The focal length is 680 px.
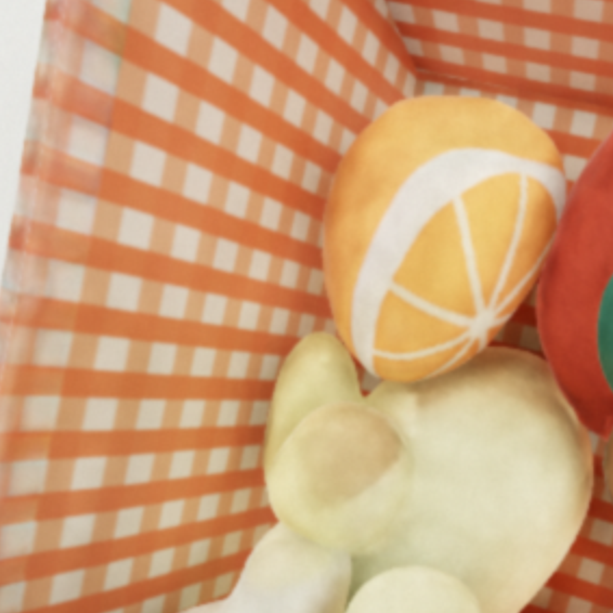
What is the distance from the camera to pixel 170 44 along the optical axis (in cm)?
12.2

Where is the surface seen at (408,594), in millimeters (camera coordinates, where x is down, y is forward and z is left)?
(47, 105, -17)

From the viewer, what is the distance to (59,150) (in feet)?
0.365

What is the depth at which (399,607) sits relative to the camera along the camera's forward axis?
104mm

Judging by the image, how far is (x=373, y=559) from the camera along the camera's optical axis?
12.4 cm

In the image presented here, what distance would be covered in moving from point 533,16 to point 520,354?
71 millimetres

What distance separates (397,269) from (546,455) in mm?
46

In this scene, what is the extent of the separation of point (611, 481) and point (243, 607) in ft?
0.230

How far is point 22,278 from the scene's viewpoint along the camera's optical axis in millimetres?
110

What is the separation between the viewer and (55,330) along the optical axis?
11.5cm

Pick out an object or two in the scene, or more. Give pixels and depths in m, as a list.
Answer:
- toy orange (460, 250): 0.125 m

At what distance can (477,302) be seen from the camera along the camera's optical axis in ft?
0.409

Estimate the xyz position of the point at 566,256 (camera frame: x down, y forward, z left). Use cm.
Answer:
(-0.9, 11.8, -4.7)

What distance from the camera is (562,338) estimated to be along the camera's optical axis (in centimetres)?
12.2

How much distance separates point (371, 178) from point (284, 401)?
1.88 inches
